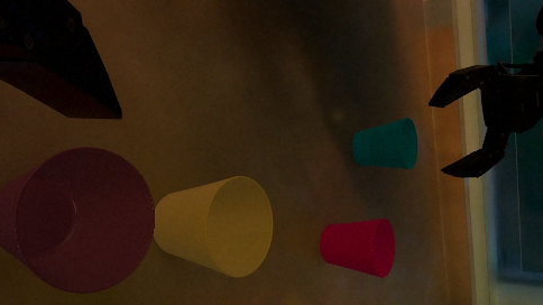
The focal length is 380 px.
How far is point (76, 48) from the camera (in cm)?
14.5
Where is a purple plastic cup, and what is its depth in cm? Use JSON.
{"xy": [80, 199], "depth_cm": 28.0}
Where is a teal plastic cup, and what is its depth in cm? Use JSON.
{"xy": [383, 153], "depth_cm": 59.3}
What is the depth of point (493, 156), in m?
0.589
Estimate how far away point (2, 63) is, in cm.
12.4
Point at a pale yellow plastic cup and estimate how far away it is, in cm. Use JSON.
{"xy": [239, 227], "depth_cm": 35.1}
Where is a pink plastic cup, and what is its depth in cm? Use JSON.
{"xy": [376, 250], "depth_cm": 56.1}
